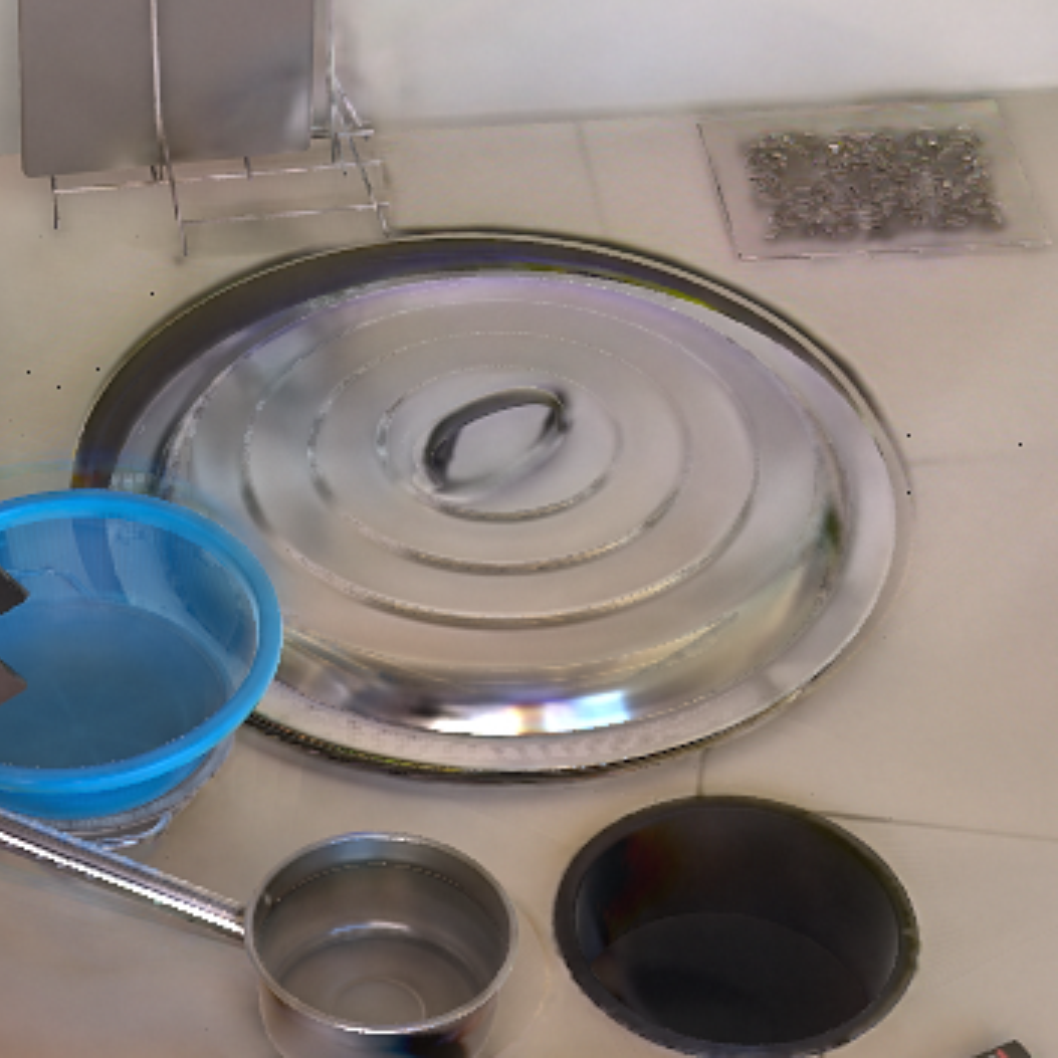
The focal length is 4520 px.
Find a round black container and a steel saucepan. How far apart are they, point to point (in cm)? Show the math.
Round black container: at (739, 884), depth ~ 311.0 cm
Steel saucepan: at (314, 929), depth ~ 289.8 cm
Offset across the image ~ 29.4 cm
Depth offset = 311.0 - 289.8 = 21.2 cm
Straight-line distance = sqrt(offset across the image**2 + depth offset**2) = sqrt(29.4**2 + 21.2**2) = 36.2 cm
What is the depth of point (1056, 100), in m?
3.694
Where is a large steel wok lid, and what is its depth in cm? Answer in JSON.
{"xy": [480, 483], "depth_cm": 321.4}
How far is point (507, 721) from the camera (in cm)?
309.2
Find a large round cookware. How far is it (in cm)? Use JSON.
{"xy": [272, 296], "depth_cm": 348.2}
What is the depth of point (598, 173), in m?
3.608
